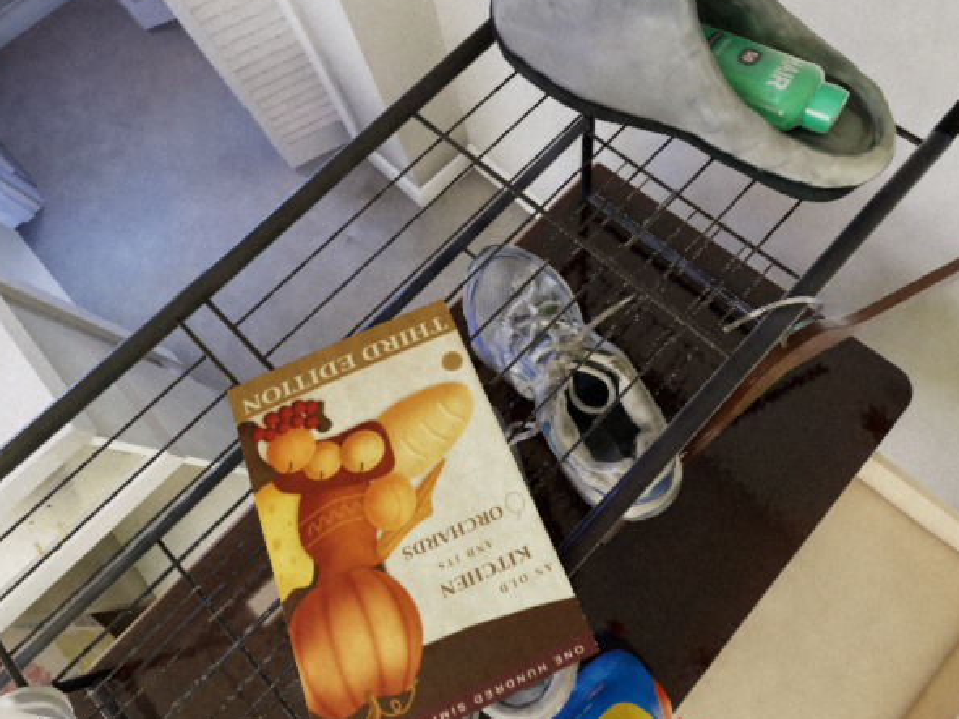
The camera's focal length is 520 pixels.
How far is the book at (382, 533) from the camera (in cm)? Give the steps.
True size ≈ 19.9 cm
Opposite edges: (304, 356), (464, 717)
Size in the image = √((464 - 304)² + (717 - 356)²) = 395 px
Distance = focal length × true size / size in the image = 520 × 19.9 / 395 = 26.2 cm
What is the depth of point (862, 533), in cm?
66.3
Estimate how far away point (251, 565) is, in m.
0.595
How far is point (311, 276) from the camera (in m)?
1.602
